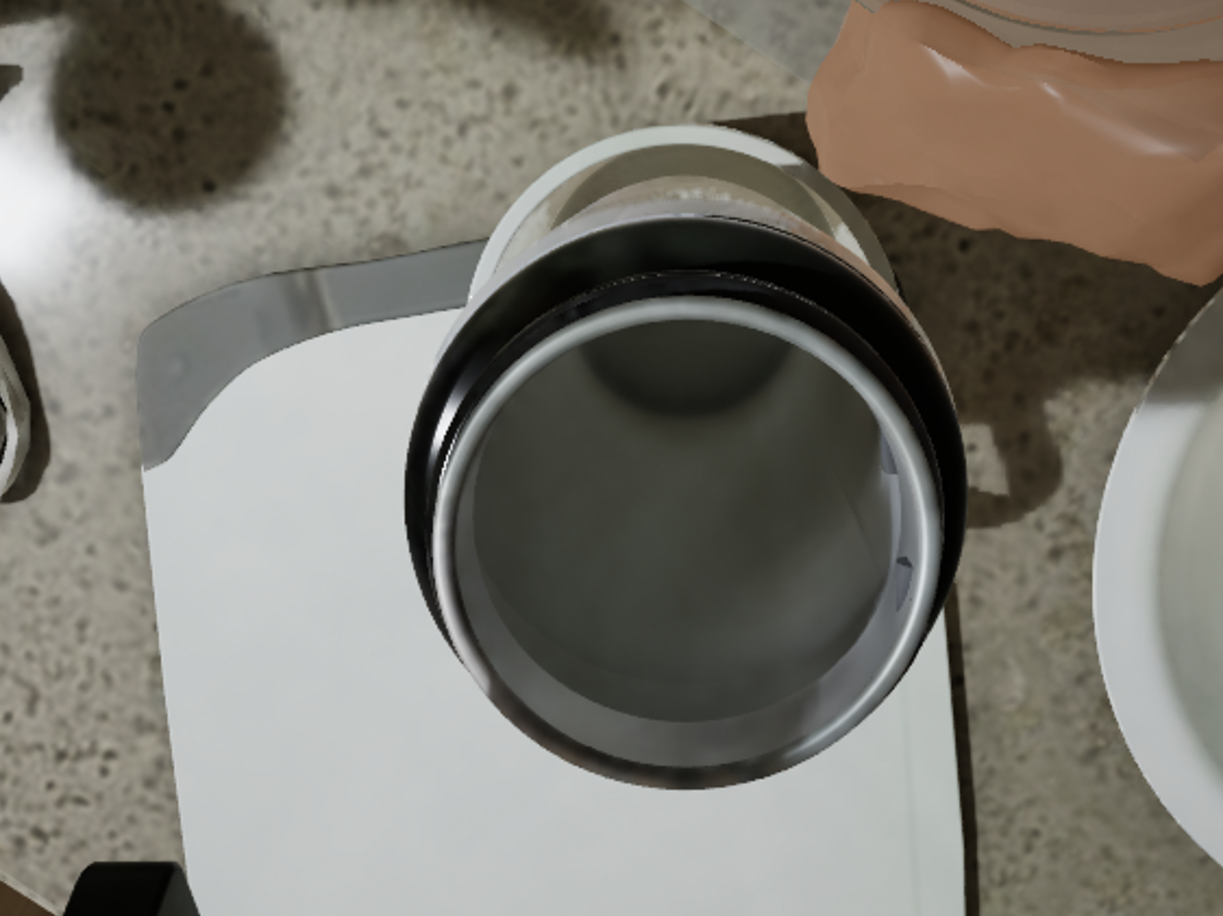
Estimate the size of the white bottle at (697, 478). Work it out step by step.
True size ≈ 6.4 cm
Opposite edges: (483, 693), (889, 287)
Apparent size = √((889 - 483)² + (693 - 287)²) = 574 px
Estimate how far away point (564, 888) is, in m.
0.383
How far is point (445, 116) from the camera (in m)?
0.360
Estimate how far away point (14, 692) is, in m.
0.384
